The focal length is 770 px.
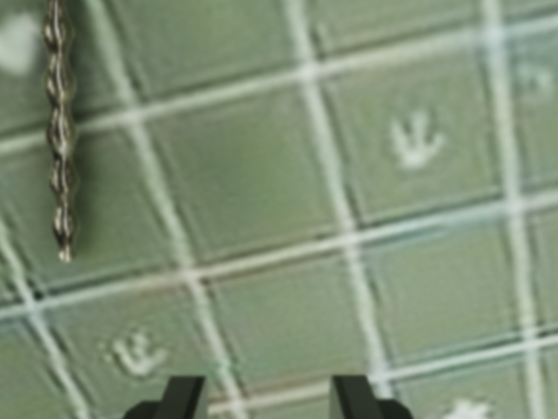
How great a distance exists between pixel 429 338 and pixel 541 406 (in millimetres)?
48

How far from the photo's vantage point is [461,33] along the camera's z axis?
0.194 meters

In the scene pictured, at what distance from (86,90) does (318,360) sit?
106 millimetres

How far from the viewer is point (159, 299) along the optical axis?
229 mm

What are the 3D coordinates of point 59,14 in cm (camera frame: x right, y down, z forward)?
(-5.2, -4.6, 18.6)

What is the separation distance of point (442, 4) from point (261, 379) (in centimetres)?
12.5

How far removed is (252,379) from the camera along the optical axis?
24.2 cm

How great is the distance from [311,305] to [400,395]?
45mm

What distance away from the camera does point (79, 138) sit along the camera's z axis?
206 millimetres

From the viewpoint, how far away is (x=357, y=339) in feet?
0.774

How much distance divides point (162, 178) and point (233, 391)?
0.248 ft

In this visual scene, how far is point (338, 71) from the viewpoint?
0.650 feet

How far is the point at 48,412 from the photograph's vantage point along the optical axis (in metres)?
0.247

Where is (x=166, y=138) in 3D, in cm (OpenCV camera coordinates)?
(-3.0, -1.9, 20.6)

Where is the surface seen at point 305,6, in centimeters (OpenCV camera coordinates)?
(0.7, -5.0, 19.1)

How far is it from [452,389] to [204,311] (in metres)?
0.083

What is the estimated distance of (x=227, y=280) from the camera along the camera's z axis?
22.6 centimetres

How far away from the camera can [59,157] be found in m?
0.202
